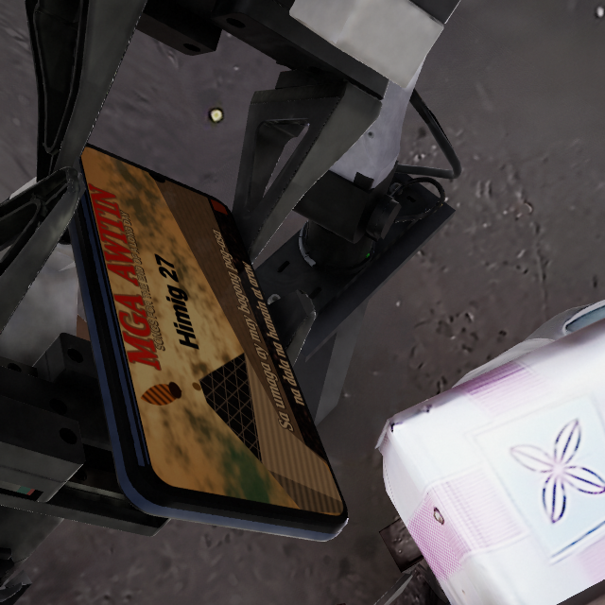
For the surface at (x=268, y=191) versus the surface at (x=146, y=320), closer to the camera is the surface at (x=146, y=320).
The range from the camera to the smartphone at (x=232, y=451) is 24.5 cm.
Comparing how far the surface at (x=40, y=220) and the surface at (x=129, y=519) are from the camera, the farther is the surface at (x=129, y=519).
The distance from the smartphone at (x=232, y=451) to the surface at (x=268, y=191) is 12.5 cm.
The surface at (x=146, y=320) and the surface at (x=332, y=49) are 12.1 cm apart.
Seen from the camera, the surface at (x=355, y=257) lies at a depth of 82.8 cm.
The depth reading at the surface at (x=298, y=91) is 34.8 cm.
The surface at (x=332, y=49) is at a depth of 31.7 cm.
